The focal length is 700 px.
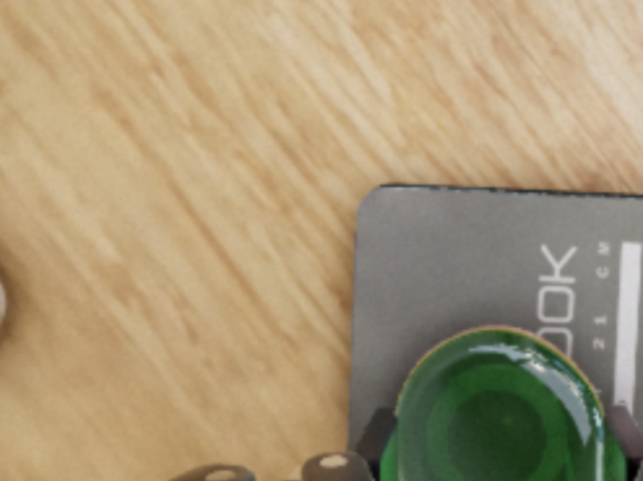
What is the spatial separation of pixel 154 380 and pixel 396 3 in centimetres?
12.5

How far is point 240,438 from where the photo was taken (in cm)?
21.0

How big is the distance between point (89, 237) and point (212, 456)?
0.07 meters

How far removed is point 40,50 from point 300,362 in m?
0.11

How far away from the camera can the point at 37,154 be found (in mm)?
217

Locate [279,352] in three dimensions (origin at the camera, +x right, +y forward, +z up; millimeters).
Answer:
(-9, 204, -31)

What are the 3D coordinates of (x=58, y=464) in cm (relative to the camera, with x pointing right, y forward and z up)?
(-7.0, 22.4, -6.3)

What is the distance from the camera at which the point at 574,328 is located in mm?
176

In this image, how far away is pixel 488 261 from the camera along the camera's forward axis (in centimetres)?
18.0

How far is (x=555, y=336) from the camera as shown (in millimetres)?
177

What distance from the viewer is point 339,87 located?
0.633 feet

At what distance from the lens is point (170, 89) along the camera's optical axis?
0.673 ft

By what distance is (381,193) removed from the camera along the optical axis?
18.6 centimetres

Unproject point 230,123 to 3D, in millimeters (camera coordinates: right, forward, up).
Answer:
(-23, 202, 33)

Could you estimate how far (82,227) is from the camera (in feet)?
0.71
